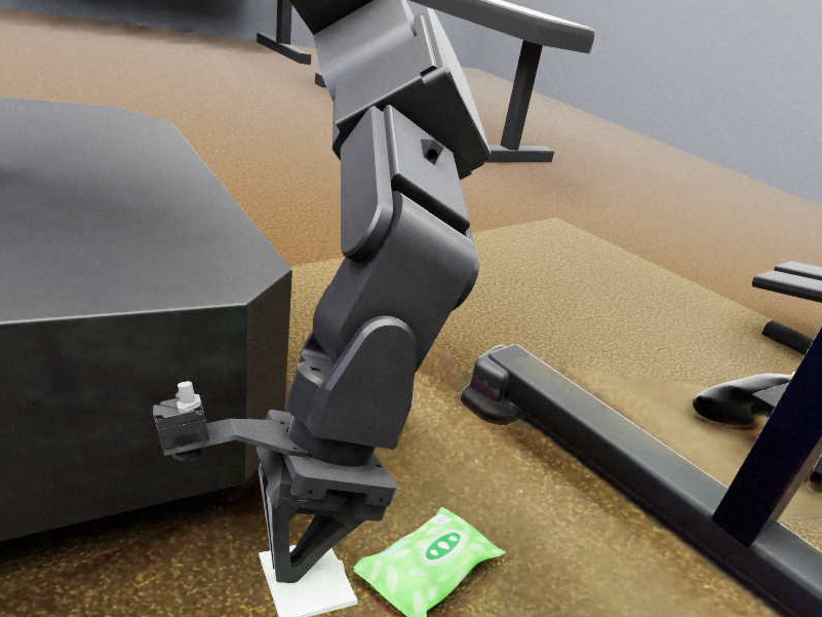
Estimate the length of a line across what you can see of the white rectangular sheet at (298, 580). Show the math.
Actual size ≈ 5.0 cm
Endpoints: (270, 588), (343, 569)
Size in pixels = √((343 − 270)² + (588 − 569)²) = 75 px
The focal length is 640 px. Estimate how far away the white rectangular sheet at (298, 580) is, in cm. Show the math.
Depth = focal length × actual size ÷ size in pixels = 640 × 5.0 ÷ 75 = 42.7 cm
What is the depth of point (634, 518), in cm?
82.8
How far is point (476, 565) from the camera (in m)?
0.70
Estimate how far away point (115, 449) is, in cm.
55.6
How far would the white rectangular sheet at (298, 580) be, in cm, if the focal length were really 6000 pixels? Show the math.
Depth = focal length × actual size ÷ size in pixels = 6000 × 5.0 ÷ 75 = 400.0 cm
